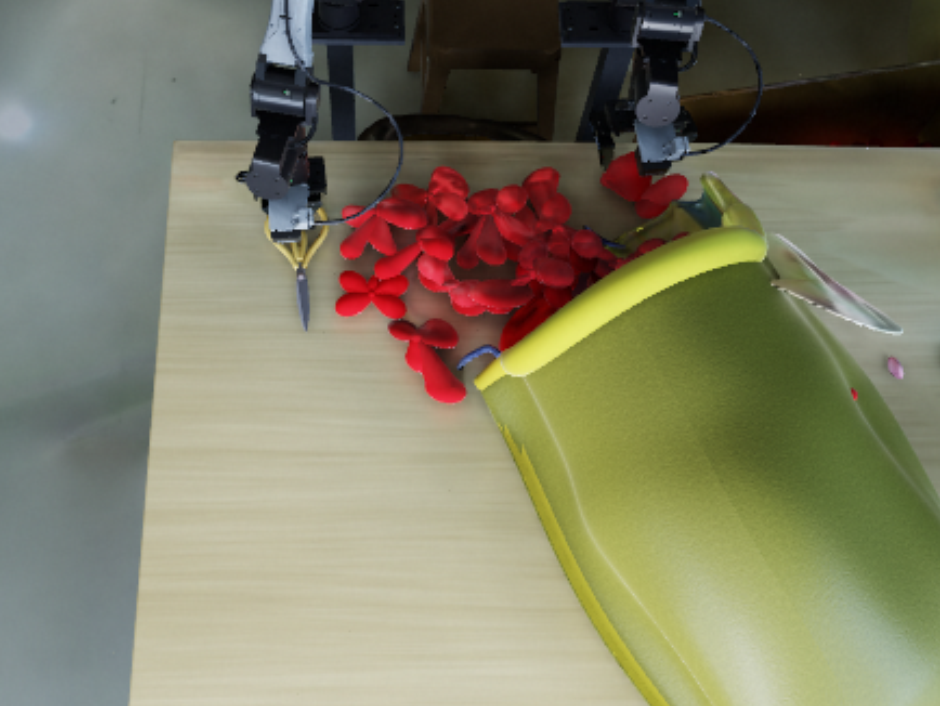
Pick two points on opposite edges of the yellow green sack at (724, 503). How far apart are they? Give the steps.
Actual size ≈ 46.8 cm
Edges: (566, 578), (898, 422)
Size in pixels = sqrt((898 - 566)^2 + (578 - 422)^2) = 367 px
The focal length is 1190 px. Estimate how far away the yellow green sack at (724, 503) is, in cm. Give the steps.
Depth = focal length * actual size / size in pixels = 1190 * 46.8 / 367 = 151.7 cm
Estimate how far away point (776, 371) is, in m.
1.405
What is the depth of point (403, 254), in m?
1.720
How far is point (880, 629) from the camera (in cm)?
134.6
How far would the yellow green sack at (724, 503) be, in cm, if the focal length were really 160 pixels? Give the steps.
Depth = focal length * actual size / size in pixels = 160 * 46.8 / 367 = 20.4 cm
